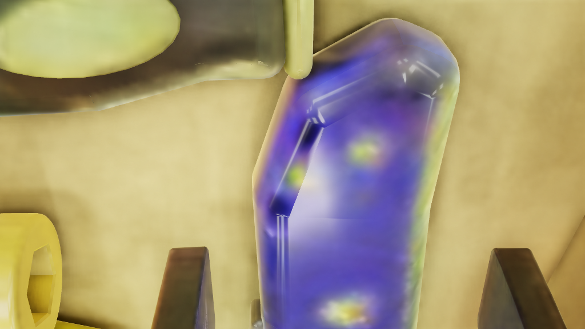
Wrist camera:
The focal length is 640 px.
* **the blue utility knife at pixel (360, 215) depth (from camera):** 11.8 cm
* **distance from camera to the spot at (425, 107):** 10.7 cm
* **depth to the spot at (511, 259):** 11.8 cm
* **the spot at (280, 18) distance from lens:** 10.1 cm
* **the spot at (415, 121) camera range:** 10.8 cm
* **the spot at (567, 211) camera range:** 14.7 cm
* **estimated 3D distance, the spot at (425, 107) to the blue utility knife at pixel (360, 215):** 2.4 cm
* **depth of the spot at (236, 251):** 14.6 cm
